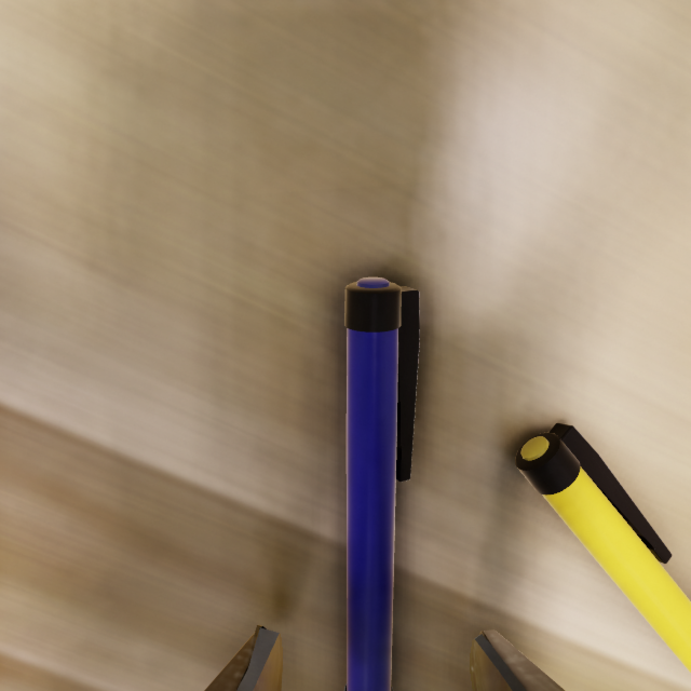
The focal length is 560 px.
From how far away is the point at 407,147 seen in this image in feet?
0.318

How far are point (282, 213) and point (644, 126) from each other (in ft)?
0.210

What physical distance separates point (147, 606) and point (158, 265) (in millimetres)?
77

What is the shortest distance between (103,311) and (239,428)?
34 millimetres

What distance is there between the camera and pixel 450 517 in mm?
119

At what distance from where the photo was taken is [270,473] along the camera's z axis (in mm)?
115

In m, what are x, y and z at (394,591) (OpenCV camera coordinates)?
(0.011, 0.054, 0.124)

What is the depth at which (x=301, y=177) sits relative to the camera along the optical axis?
0.098 meters

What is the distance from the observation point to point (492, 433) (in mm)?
113

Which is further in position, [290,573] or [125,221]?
[290,573]

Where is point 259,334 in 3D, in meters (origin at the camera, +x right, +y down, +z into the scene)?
(-0.016, -0.002, 0.107)

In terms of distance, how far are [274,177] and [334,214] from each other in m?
0.012

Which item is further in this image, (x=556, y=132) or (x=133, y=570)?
(x=133, y=570)

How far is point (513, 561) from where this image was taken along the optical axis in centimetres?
12.2

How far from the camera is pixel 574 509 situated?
0.107 meters

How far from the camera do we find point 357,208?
0.100 meters
